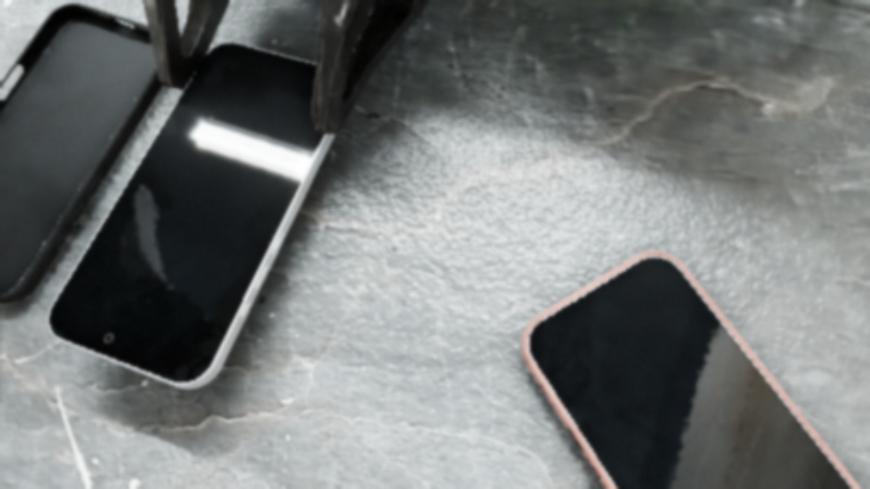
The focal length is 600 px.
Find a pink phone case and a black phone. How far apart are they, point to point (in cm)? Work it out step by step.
Pink phone case: at (544, 382), depth ~ 22.9 cm
Black phone: at (213, 174), depth ~ 24.7 cm
Difference across the image ~ 15.7 cm
Depth difference = 24.7 - 22.9 = 1.8 cm
Total distance = sqrt(difference across the image**2 + depth difference**2) = sqrt(15.7**2 + 1.8**2) = 15.8 cm
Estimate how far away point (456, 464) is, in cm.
23.4
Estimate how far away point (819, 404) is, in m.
0.228
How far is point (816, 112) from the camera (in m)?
0.265
